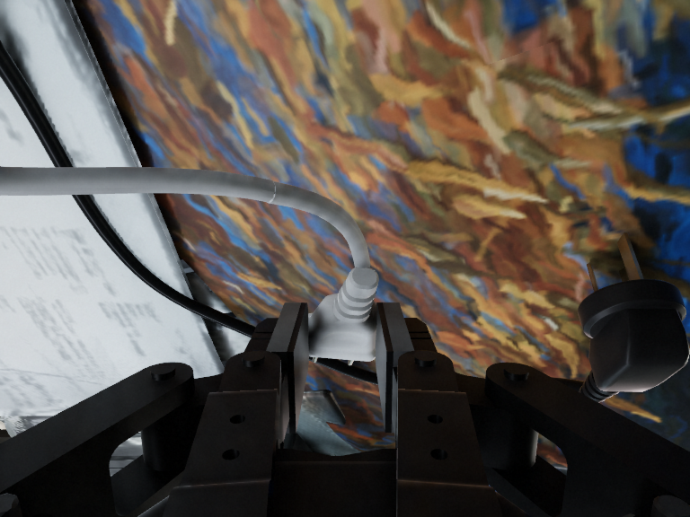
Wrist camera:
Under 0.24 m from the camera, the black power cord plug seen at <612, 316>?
Yep.
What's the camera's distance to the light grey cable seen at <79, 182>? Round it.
About 0.07 m from the camera.
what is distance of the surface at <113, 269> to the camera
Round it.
I'd say 0.24 m.
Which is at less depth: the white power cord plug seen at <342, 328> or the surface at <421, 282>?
The white power cord plug seen at <342, 328> is in front.
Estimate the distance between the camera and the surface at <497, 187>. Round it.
Somewhere near 0.18 m.
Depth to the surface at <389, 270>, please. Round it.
Depth: 0.22 m.
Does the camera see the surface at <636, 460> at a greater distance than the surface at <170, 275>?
Nope.
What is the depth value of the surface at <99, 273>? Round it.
The depth is 0.24 m.
